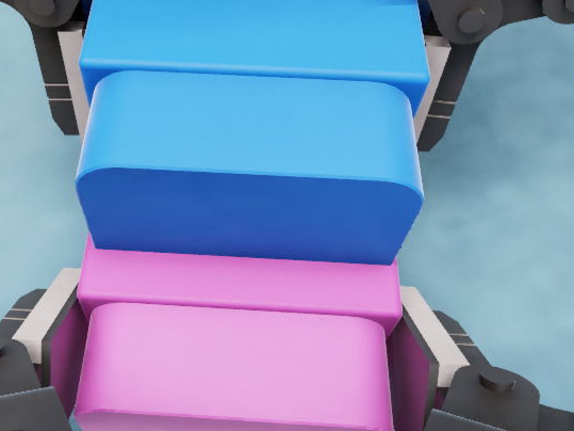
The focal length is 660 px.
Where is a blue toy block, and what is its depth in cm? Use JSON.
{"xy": [203, 62], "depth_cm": 11.7}
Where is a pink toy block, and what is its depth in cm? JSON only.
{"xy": [258, 337], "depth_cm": 12.3}
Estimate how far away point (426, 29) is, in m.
0.134
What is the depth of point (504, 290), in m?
0.179
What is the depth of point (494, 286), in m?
0.180
